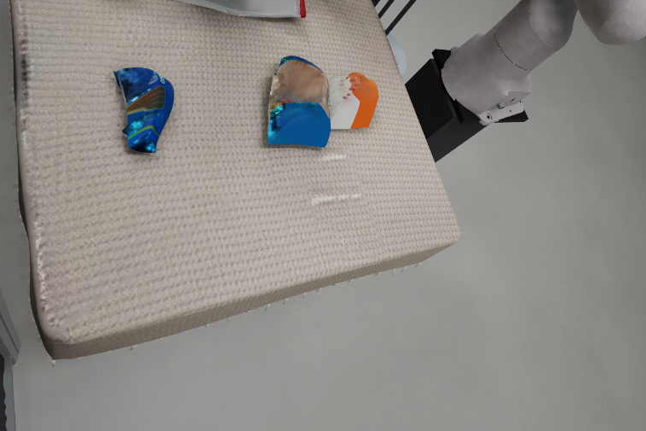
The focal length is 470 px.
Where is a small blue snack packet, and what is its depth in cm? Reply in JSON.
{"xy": [152, 113], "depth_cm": 57.5}
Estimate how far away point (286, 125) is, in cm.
67.0
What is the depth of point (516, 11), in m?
0.824
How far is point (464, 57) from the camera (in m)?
0.923
